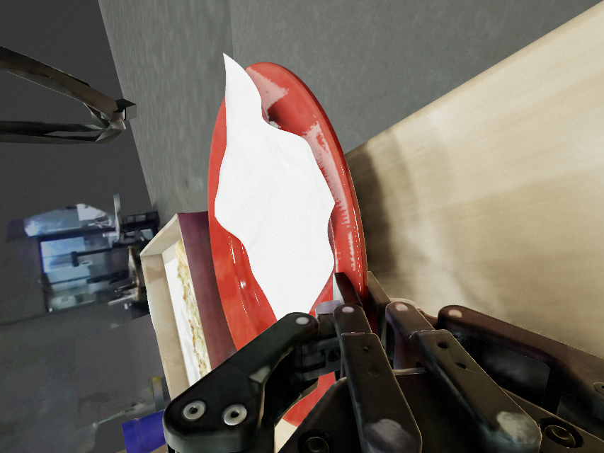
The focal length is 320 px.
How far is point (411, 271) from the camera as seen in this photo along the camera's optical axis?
0.546ft

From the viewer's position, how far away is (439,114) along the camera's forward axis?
0.459 ft

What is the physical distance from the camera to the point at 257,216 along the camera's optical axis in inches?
11.47

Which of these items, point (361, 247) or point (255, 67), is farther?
point (255, 67)

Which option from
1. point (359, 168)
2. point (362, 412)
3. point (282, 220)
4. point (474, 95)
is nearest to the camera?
point (362, 412)

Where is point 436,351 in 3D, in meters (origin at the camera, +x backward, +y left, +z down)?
(-0.091, -0.038, 0.035)

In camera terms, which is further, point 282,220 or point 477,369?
point 282,220

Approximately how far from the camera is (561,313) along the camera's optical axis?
113mm

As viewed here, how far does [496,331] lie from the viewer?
10.7 cm

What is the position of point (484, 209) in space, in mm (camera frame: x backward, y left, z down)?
(-130, -74, -7)

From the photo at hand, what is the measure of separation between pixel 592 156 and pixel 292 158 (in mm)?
147

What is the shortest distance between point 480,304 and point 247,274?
0.777 feet

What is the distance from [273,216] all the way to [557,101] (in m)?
0.188

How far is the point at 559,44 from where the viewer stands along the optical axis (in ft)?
0.335

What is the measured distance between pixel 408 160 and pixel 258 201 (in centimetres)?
15.7

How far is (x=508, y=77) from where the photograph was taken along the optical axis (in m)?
0.116

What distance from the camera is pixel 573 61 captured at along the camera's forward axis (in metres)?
0.100
